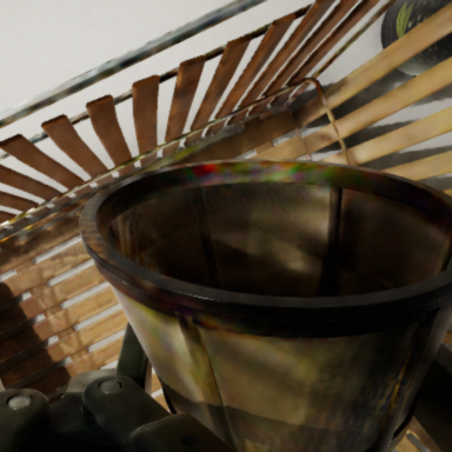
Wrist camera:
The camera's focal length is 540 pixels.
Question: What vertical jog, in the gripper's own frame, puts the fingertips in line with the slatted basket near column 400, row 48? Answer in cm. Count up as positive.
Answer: 9.5

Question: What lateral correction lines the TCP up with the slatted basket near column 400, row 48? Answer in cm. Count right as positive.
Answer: 5.2

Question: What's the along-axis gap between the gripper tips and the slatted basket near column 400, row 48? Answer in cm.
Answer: 4.6

